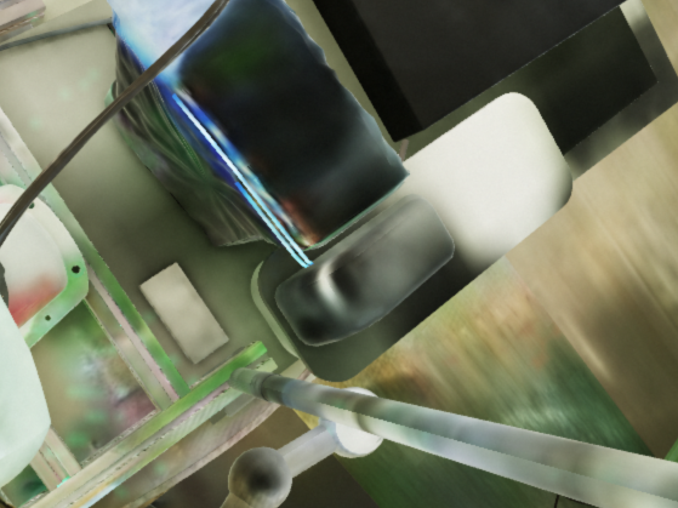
**Question:** Ranking the off-white rectangular block at (199, 330) and the dark grey rounded container at (329, 296) by distance from the camera, which comes out farther?
A) the dark grey rounded container
B) the off-white rectangular block
**Answer:** B

**Question:** Q: distance between the off-white rectangular block at (199, 330) and the dark grey rounded container at (329, 296)?
A) 22 cm
B) 34 cm
C) 81 cm
D) 52 cm
**Answer:** A

**Question:** Is distance camera to the surface at (645, 86) smaller than 240 cm?
A) No
B) Yes
**Answer:** B

**Question:** Quick one: depth of the surface at (336, 321)?
A) 138 cm
B) 80 cm
C) 240 cm
D) 417 cm
**Answer:** B

**Question:** What's the range from the camera to the surface at (533, 215)?
A) 100 cm
B) 62 cm
**Answer:** A

**Question:** what depth is the surface at (500, 170) at
A) 165 cm
B) 98 cm
**Answer:** B

**Question:** From the surface at (434, 62), how far is the surface at (533, 215)?
A) 205 cm
B) 99 cm
C) 48 cm
D) 23 cm
**Answer:** D

**Question:** Measure the straight-line distance from the surface at (184, 411) to the surface at (500, 170).
A) 103 cm
B) 70 cm
C) 32 cm
D) 47 cm
**Answer:** D

